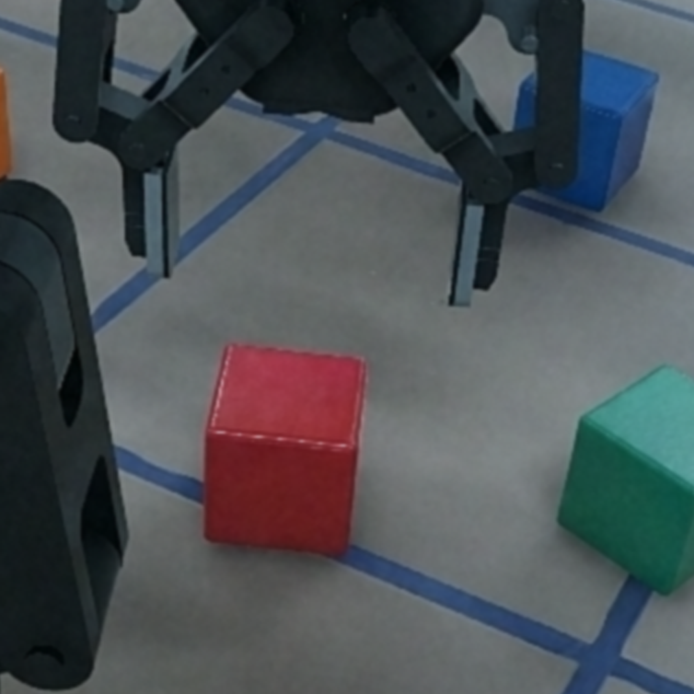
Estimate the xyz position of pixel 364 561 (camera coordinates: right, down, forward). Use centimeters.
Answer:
(0.6, 7.2, 51.1)

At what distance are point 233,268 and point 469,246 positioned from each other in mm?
208

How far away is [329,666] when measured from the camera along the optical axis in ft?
1.550

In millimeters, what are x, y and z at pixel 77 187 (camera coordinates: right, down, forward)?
(-118, -69, 687)

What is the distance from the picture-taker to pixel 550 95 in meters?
0.425

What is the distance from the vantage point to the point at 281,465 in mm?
488

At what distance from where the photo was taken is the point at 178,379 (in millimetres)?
583

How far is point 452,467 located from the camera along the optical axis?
0.554 m

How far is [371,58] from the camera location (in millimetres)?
415

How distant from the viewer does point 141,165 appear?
0.447 m

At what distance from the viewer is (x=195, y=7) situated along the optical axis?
41.9 centimetres
